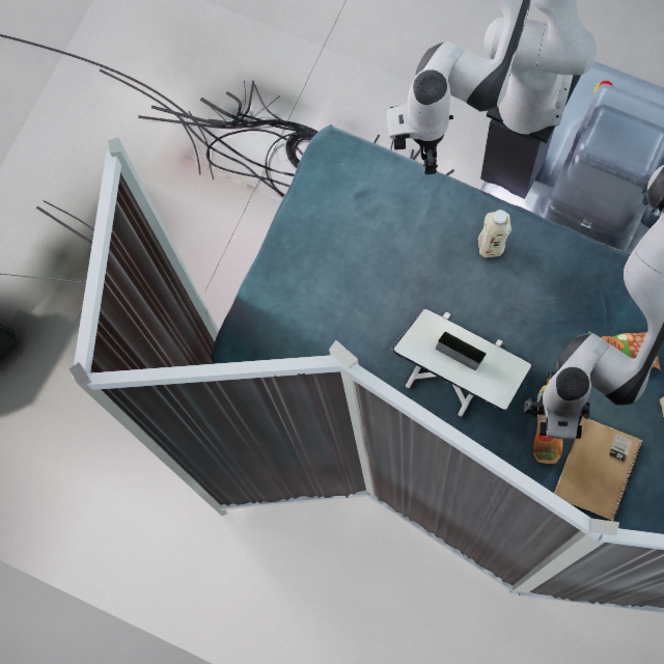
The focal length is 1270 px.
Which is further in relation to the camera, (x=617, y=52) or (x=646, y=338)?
(x=617, y=52)

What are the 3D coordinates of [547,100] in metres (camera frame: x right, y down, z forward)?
(0.526, -0.566, 3.089)

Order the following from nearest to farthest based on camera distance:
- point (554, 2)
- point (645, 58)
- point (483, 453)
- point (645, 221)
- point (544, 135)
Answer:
point (483, 453) < point (554, 2) < point (544, 135) < point (645, 221) < point (645, 58)

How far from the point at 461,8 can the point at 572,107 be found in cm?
68.3

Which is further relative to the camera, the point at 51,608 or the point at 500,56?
the point at 51,608

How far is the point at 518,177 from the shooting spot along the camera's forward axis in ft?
11.413

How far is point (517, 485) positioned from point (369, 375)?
304 mm

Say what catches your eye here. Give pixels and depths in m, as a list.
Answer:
- rectangular block [464, 351]: 2.947 m
- white board [420, 335]: 2.998 m
- brown spiral notebook [587, 485]: 2.978 m
- beige milk tea bottle [496, 241]: 3.038 m

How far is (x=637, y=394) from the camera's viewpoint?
2.666m

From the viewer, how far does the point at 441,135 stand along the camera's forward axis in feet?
8.835

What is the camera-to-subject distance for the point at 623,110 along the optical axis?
3.314m

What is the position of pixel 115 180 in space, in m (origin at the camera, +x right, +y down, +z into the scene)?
(-0.386, -0.271, 2.260)

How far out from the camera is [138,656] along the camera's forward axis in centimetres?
366.2

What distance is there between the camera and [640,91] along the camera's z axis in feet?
12.039

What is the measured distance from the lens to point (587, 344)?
105.46 inches

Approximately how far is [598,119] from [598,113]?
0.018m

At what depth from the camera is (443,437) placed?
2.112 metres

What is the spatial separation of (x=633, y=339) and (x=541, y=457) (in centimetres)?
36.9
